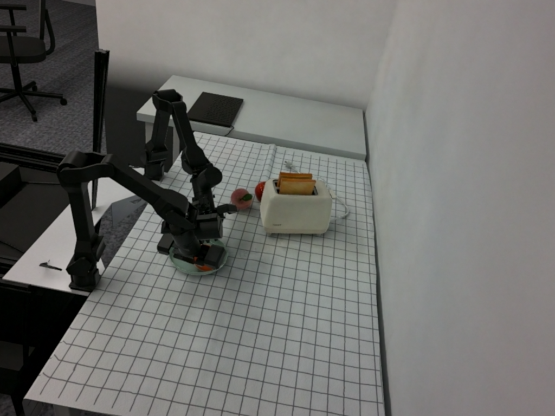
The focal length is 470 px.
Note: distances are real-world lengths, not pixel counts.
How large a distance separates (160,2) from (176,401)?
2068 millimetres

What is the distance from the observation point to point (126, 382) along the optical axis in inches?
42.03

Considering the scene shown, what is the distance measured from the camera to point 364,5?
7.588 ft

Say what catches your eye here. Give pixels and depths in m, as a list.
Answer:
- pink peach (236, 199): 1.655 m
- white toaster (317, 213): 1.551 m
- keyboard (218, 115): 2.222 m
- toasted bread slice (294, 184): 1.509 m

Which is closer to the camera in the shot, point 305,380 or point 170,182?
point 305,380

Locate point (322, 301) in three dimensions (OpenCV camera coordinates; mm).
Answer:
(133, 275, 1368)

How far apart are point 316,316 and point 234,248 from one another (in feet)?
1.169

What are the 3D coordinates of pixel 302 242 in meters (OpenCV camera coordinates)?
(0.085, 0.118, 1.583)

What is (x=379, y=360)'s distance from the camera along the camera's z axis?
1.217 m

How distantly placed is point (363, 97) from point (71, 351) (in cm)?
198.7

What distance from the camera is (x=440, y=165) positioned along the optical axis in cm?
110.1

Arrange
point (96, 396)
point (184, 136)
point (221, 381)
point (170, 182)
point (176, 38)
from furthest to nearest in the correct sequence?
1. point (176, 38)
2. point (170, 182)
3. point (184, 136)
4. point (221, 381)
5. point (96, 396)

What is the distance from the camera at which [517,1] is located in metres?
0.839

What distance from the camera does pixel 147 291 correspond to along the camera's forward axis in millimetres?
1303

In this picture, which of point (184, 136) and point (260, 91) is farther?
point (260, 91)

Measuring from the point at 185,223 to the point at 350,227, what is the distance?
0.744 metres

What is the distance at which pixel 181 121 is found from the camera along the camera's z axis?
145.0 centimetres

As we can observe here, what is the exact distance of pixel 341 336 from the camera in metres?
1.271
